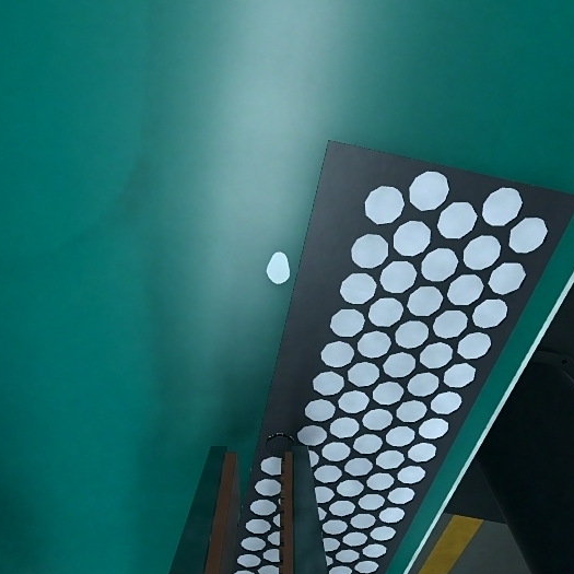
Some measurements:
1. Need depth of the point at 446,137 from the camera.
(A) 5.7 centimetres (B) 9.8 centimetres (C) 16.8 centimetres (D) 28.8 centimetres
B
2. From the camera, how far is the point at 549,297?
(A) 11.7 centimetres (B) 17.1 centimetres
A
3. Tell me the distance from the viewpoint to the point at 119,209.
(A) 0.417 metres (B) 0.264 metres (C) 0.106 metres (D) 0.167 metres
C
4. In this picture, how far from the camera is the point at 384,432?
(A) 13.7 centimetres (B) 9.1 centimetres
A
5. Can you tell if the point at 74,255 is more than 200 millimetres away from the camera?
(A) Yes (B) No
B
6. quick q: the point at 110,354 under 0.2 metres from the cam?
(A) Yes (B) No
A
